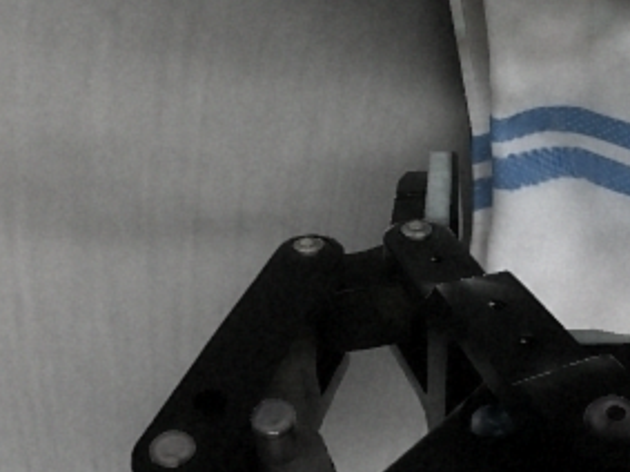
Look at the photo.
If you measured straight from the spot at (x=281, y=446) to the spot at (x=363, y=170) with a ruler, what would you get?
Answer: Approx. 118 millimeters
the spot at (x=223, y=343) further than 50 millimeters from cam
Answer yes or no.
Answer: Yes
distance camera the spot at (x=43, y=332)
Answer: Approx. 169 millimeters
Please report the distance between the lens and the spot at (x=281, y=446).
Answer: Approx. 80 millimeters
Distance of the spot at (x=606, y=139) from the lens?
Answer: Approx. 178 millimeters
